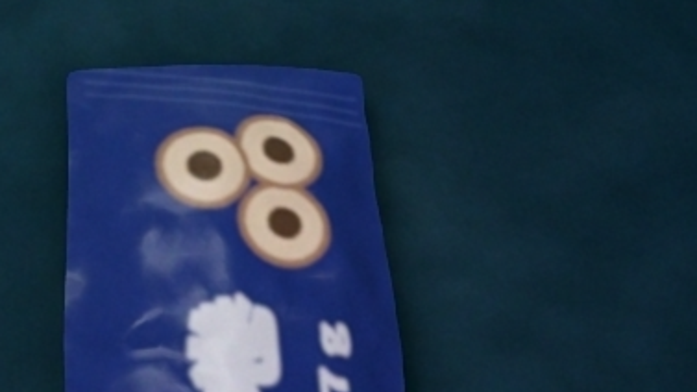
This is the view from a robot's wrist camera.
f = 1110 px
pixel x=370, y=169 distance to camera (centimeters): 23
distance from camera to pixel x=82, y=374 (centimeters): 20
nearer the camera, pixel x=108, y=82 or pixel x=84, y=343: pixel x=84, y=343
sensor-to-pixel x=98, y=324 distance (centimeters): 20
camera range to pixel x=130, y=317 (centimeters): 20
depth reading for pixel x=387, y=381 (centimeters): 21
